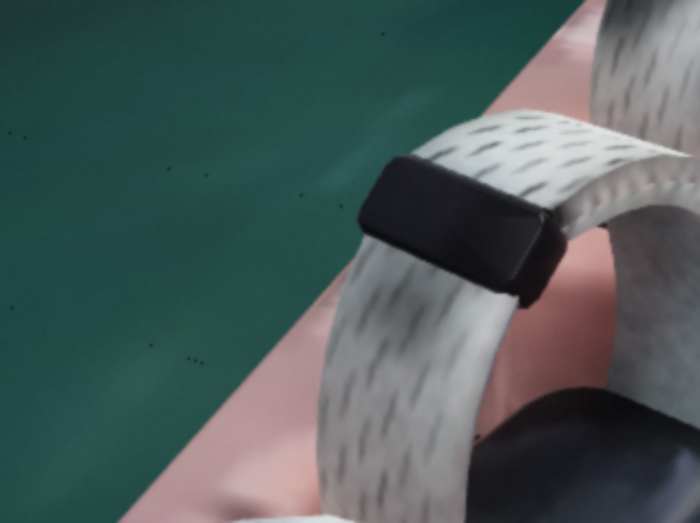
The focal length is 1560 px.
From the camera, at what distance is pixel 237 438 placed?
0.190 meters

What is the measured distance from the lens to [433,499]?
154mm

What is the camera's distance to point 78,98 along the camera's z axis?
367mm

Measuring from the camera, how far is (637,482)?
7.50 inches

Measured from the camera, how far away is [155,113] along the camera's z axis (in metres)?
0.357

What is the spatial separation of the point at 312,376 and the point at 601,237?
49 mm

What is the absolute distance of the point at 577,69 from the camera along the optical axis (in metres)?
0.268

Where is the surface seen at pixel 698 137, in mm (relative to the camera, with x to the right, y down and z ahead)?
(49, -17, 217)

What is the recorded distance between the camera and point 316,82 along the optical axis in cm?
36.4

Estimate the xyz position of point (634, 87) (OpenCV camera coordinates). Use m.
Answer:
(0.041, -0.025, 0.222)

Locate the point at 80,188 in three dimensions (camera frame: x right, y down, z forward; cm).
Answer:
(-5.5, -1.5, 32.9)

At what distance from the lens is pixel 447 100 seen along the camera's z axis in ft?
1.148

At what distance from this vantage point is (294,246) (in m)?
0.301
